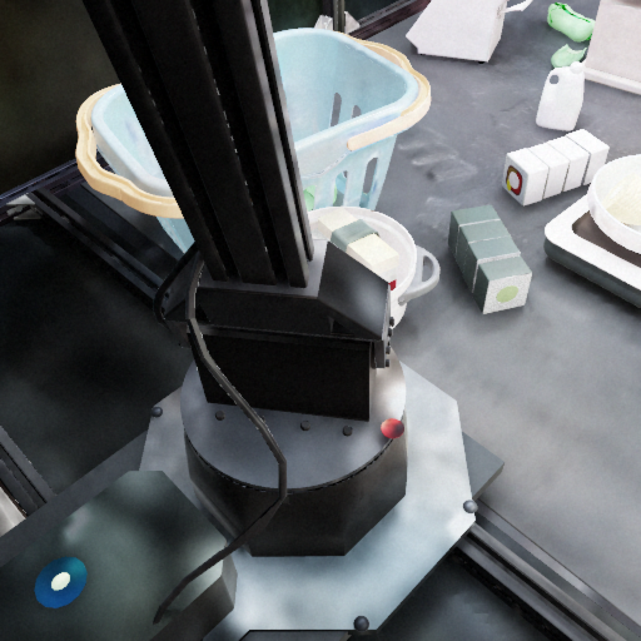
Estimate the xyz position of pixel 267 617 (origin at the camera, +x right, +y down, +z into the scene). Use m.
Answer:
(-0.028, 0.158, 0.350)

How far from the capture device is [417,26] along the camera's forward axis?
0.818 metres

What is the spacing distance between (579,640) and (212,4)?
0.348 meters

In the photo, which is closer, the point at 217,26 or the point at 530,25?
the point at 217,26

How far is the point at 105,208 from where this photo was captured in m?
0.657

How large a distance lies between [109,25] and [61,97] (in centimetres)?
54.7

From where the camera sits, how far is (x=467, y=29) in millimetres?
796

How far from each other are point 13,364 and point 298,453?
11.88 inches

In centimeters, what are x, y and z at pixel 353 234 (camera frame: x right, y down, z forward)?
(2.5, -6.5, 50.1)

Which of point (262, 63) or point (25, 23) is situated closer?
point (262, 63)

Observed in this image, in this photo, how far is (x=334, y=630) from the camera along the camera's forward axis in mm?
346

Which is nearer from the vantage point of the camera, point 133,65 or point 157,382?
point 133,65

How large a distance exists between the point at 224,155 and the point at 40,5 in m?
0.508

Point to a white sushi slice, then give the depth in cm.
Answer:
(550, 189), 62.5 cm

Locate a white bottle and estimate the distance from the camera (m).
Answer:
[566,107], 0.694 m

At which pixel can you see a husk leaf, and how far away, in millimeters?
(561, 60), 816 millimeters

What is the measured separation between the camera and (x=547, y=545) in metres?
0.401

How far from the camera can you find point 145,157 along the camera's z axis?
1.939ft

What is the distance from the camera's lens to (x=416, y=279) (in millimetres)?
496

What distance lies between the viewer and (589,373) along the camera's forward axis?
48.8 cm

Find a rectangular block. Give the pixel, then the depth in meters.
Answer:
(476, 212), 0.564 meters
